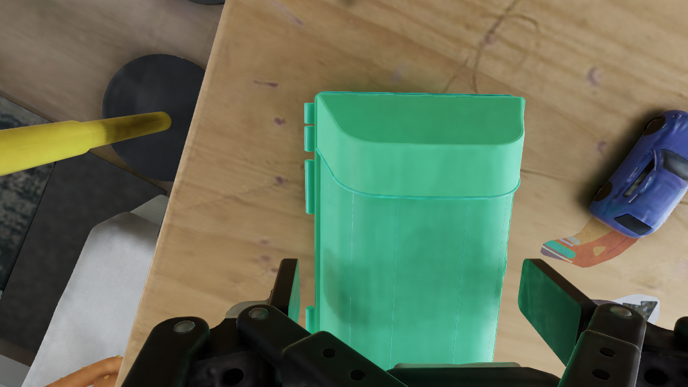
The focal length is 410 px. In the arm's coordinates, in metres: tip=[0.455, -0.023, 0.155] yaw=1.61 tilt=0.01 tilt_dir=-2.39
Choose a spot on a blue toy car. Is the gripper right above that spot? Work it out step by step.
Blue toy car: at (636, 212)
Spot straight below the gripper: (388, 221)
Gap right in the picture ≈ 0.125 m
Gap up in the picture ≈ 0.012 m
Picture right, in the arm's axes = (cos(yaw), sin(yaw)) = (cos(1.61), sin(1.61)) = (-0.039, 0.999)
Picture up, in the arm's axes = (-sin(yaw), cos(yaw)) = (-0.999, -0.039)
Move = gap right · picture right + gap up · picture up = 0.125 · (-0.039, 0.999) + 0.012 · (-0.999, -0.039) = (-0.017, 0.124) m
Target = tip + move = (0.455, -0.023) + (-0.017, 0.124) = (0.438, 0.101) m
Distance to move = √((-0.017)² + 0.124²) = 0.125 m
Lined up (within 0.02 m)? 0.125 ≥ 0.02, so no
